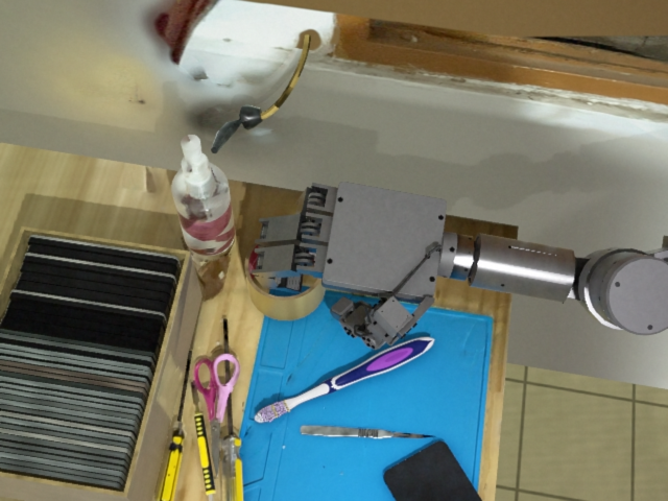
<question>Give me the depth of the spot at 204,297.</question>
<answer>936 mm</answer>
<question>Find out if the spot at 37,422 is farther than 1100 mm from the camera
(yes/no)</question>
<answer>no</answer>
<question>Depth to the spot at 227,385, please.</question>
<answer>874 mm</answer>
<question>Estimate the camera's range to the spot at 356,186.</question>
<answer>812 mm</answer>
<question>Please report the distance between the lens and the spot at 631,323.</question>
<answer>724 mm</answer>
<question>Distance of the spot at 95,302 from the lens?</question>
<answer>826 mm</answer>
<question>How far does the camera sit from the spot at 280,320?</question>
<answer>925 mm</answer>
